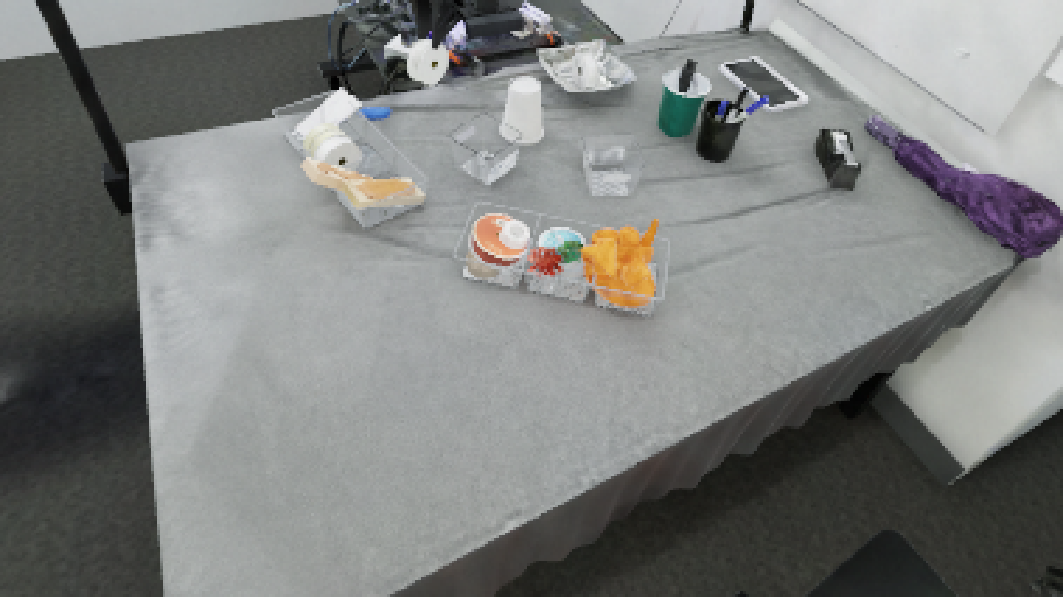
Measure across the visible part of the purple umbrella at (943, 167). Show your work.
Real size ~ 44.1 cm
Edges: (869, 118), (1057, 243)
Size in the image = sqrt((1057 - 869)**2 + (243 - 118)**2) = 226 px
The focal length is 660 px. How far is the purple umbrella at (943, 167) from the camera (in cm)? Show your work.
Distance = focal length * real size / size in the image = 660 * 44.1 / 226 = 128.8 cm
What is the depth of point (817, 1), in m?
1.650
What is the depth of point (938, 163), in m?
1.368
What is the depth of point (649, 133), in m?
1.405
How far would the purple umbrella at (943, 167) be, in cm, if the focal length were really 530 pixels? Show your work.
Distance = focal length * real size / size in the image = 530 * 44.1 / 226 = 103.4 cm
